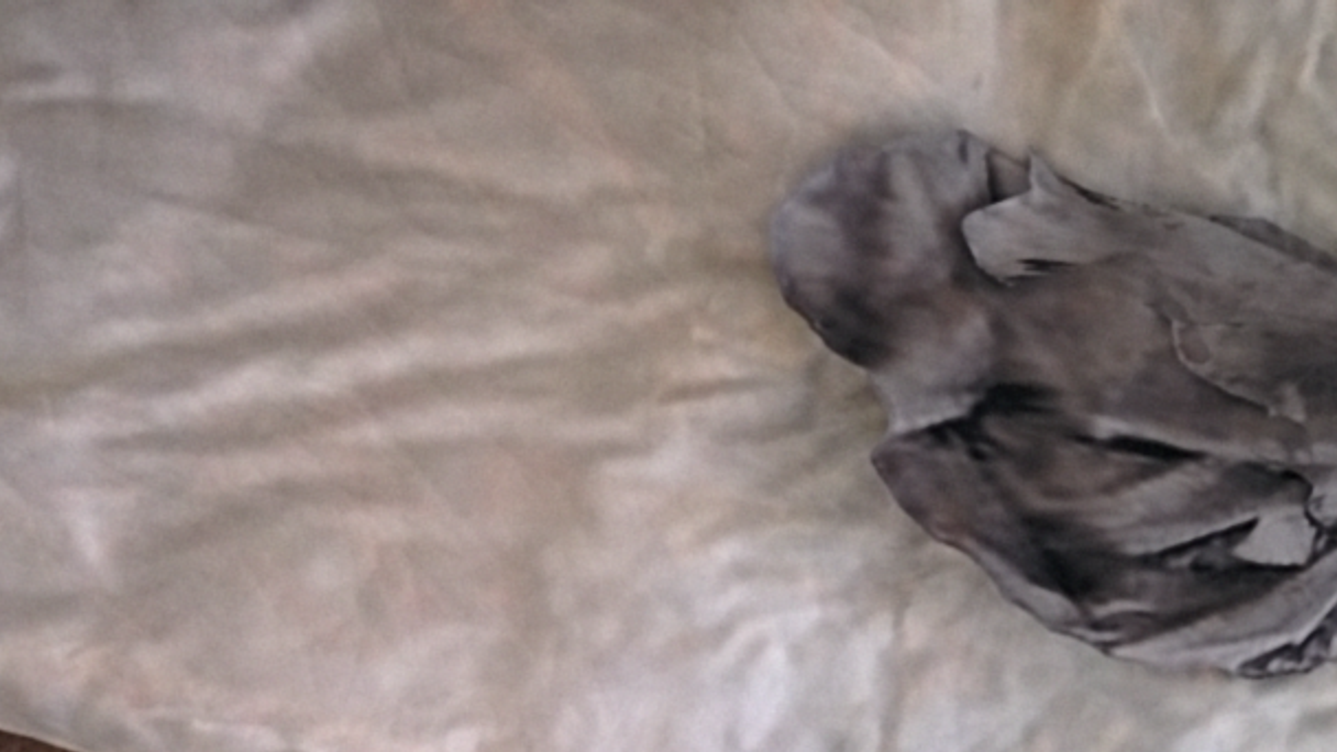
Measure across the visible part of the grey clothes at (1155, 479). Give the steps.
Actual size ≈ 38.0 cm
Edge pixels: (1101, 654), (1239, 215)
Apparent size = √((1239 - 1101)² + (654 - 215)²) = 460 px
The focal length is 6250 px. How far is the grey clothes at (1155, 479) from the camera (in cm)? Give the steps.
Distance from the camera = focal length · actual size / apparent size = 6250 · 38.0 / 460 = 516.3 cm
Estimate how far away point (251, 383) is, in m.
5.189
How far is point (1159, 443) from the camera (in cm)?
506.9
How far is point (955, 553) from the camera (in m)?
5.183
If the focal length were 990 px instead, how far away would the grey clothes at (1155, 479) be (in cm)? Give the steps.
Distance from the camera = focal length · actual size / apparent size = 990 · 38.0 / 460 = 81.8 cm
